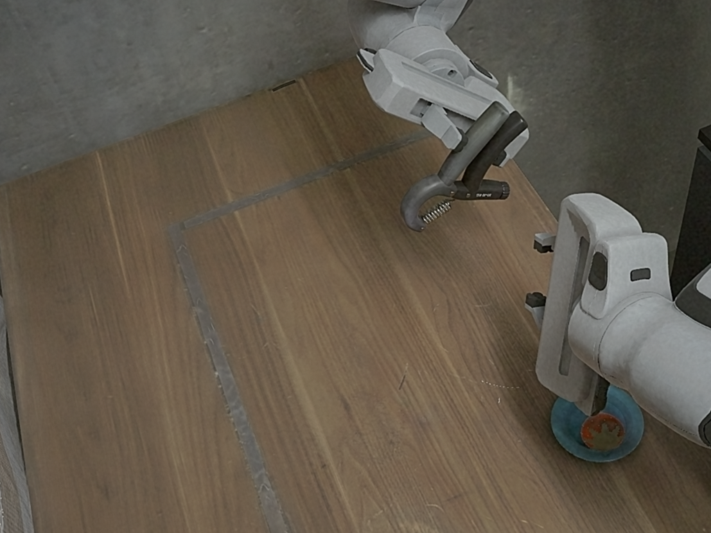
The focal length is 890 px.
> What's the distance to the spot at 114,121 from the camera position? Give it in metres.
1.39 meters
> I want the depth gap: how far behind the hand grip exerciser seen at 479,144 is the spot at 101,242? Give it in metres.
0.42 meters
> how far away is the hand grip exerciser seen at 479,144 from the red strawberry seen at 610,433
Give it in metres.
0.34 meters
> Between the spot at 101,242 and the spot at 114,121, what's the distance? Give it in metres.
0.22 meters
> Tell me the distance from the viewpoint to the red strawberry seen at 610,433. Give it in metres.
0.94 meters
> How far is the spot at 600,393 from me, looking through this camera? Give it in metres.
0.83 meters
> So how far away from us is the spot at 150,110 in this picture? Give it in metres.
1.40 meters
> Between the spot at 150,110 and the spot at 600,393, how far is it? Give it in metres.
0.87 meters
